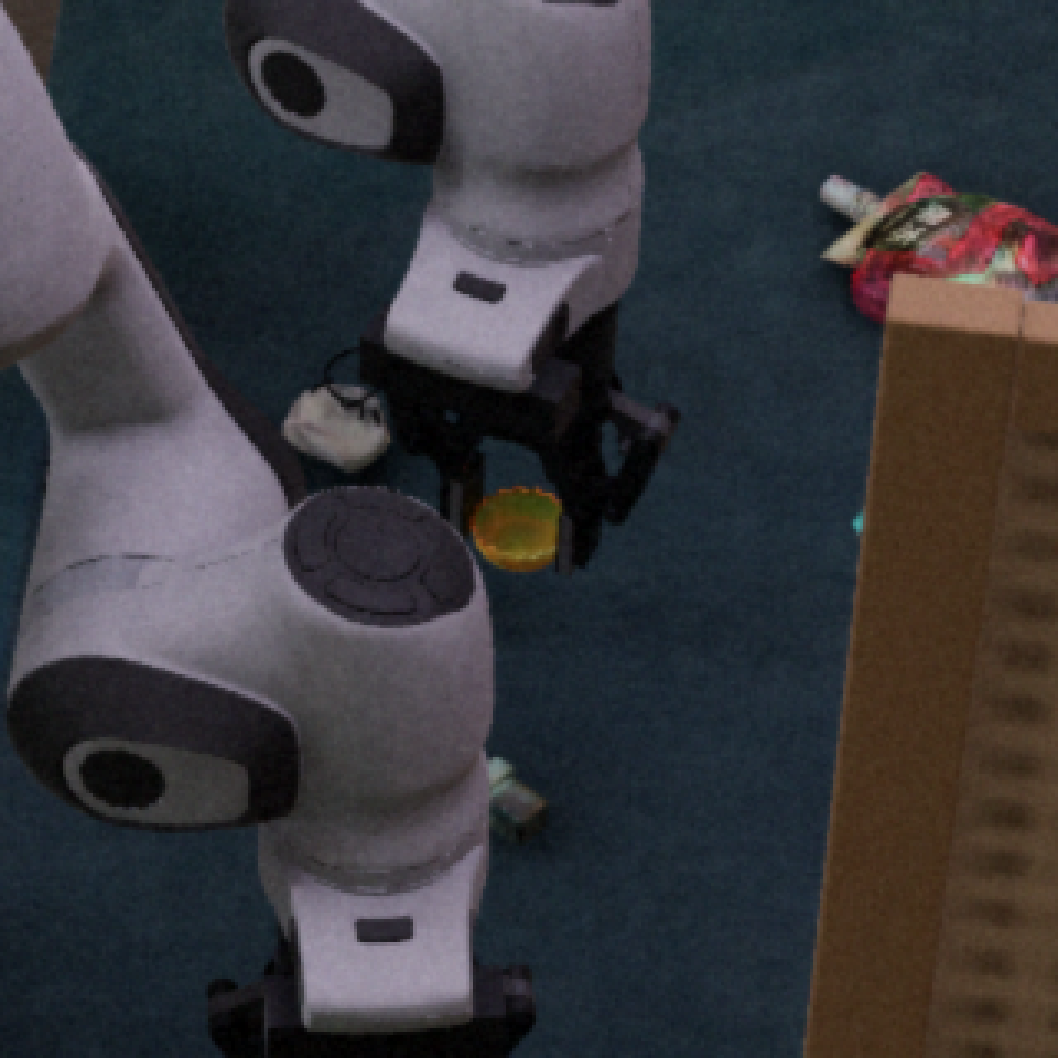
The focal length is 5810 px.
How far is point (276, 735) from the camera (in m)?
2.120
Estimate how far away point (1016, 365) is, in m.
1.344
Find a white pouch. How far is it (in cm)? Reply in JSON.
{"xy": [342, 411], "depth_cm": 269.2}
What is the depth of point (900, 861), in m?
1.469
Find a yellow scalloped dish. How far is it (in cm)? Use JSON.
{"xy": [500, 527], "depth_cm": 259.2}
